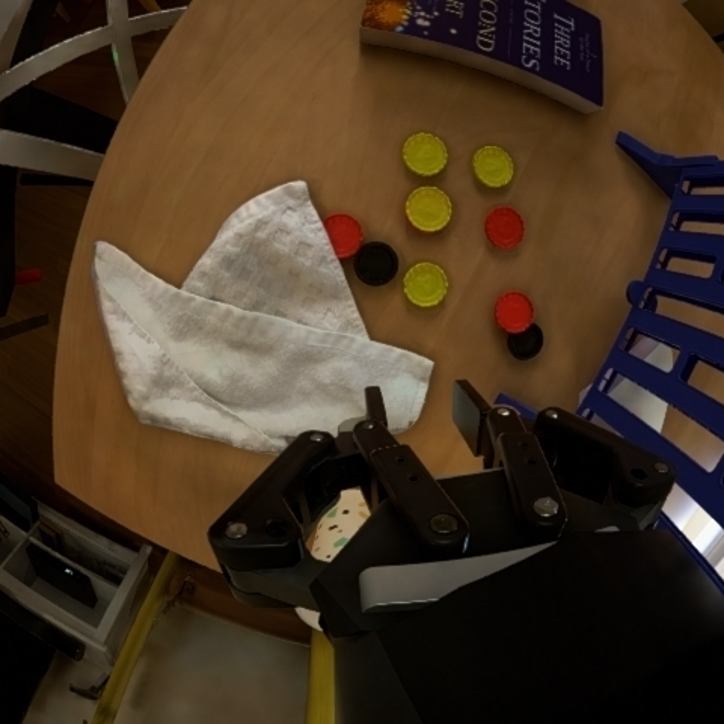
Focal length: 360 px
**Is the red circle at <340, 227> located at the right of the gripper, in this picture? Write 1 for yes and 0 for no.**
0

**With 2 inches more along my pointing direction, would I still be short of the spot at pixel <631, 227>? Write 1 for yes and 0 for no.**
1

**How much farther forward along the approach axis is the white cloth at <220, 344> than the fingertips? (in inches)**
About 3.8 inches

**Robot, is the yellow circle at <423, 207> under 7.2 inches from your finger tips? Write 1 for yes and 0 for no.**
1

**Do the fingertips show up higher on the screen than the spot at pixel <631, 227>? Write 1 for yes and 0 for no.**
0

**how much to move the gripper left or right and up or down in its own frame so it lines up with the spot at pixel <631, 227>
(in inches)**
Right by 8.6 inches; up by 4.4 inches

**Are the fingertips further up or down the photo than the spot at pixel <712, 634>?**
Up

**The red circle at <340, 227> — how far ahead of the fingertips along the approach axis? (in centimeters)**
About 9.5 centimeters

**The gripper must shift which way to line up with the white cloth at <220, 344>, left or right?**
Left

